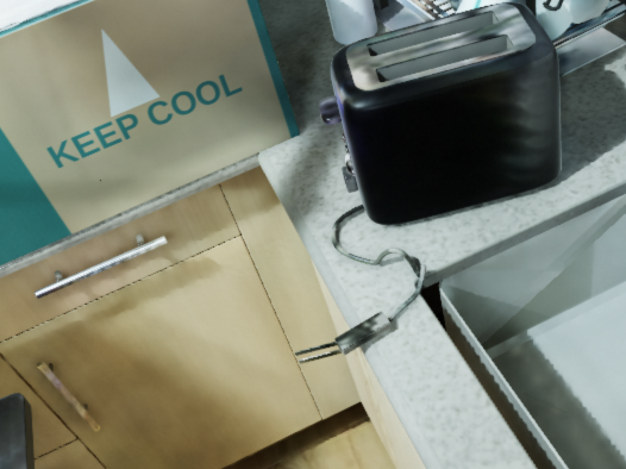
What's the depth to the door seen at column 217, row 380? (in centimeters) Digits only.
142.8
distance camera the black toaster seen at column 429, row 116
(in centimeters) Digits only.
82.3
Where along the depth axis is the surface at column 200, row 324, counting from the camera? (in centimeters) Digits only.
131.9
Estimate depth: the surface at column 79, row 323. (in centimeters) Digits only.
121.8
Tell me the distance from the viewpoint to the surface at column 4, row 406. (in centimeters) Digits only.
89.8
in the picture how much farther away the surface at column 191, row 154 is than the surface at column 455, row 68
(in centimeters) Digits only.
24.7
From this vantage point, how far off is the surface at column 31, row 145? (in centimeters) Digits only.
96.4
From this vantage point, how far off is the surface at column 255, row 85? (in centimeters) Digits only.
102.5
